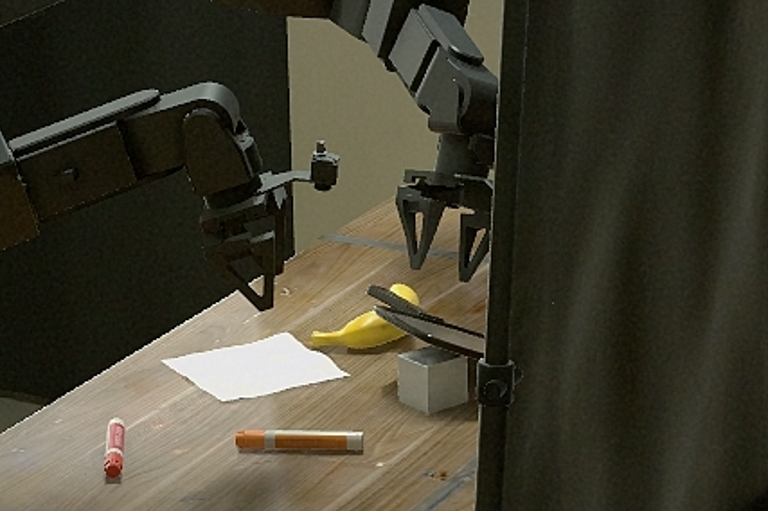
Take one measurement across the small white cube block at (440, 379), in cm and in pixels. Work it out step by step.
Actual size: about 7.1 cm
Edge pixels: (397, 379), (467, 379)
Apparent size = 467 - 397 = 70 px
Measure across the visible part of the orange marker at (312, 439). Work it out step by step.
Actual size: about 9.7 cm
Edge pixels: (264, 439), (363, 439)
Apparent size = 363 - 264 = 99 px
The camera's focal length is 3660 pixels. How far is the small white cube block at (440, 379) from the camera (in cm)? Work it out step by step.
Depth = focal length * actual size / apparent size = 3660 * 7.1 / 70 = 371.2 cm
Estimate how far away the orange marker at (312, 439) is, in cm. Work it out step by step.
Depth = focal length * actual size / apparent size = 3660 * 9.7 / 99 = 358.6 cm
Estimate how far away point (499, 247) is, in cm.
275.1
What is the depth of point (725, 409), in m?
3.335
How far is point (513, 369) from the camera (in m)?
2.783
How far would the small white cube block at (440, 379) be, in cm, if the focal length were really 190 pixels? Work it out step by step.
Depth = focal length * actual size / apparent size = 190 * 7.1 / 70 = 19.3 cm
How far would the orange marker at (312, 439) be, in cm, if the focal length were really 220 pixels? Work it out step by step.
Depth = focal length * actual size / apparent size = 220 * 9.7 / 99 = 21.6 cm
